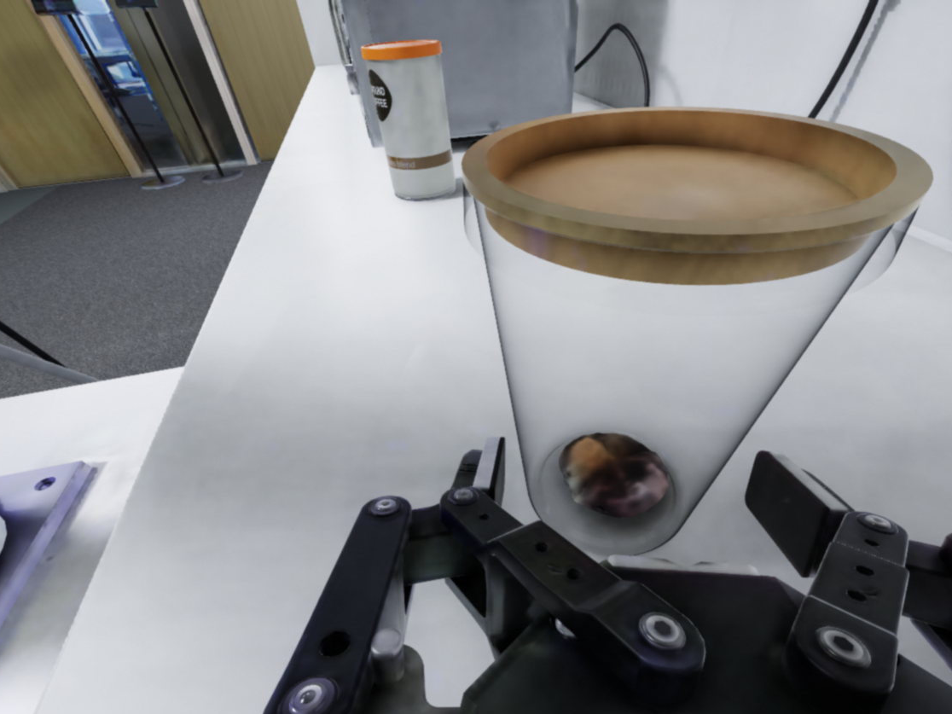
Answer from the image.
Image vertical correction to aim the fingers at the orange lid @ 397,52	up
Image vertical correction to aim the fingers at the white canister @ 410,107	up
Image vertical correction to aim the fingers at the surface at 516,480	down
